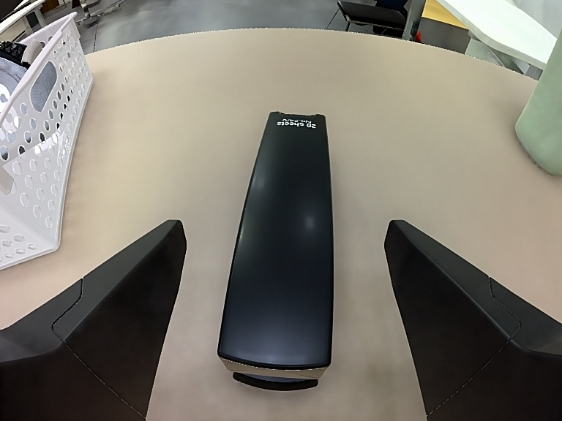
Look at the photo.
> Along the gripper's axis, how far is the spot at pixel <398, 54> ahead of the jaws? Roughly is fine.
About 8in.
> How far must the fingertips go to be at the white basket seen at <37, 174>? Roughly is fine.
About 6in.
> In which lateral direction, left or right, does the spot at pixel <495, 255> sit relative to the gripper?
Right.
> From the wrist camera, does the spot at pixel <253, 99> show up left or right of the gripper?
Left.
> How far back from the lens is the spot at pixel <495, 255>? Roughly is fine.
About 5in.
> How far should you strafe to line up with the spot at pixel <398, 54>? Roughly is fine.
Right by 4in.
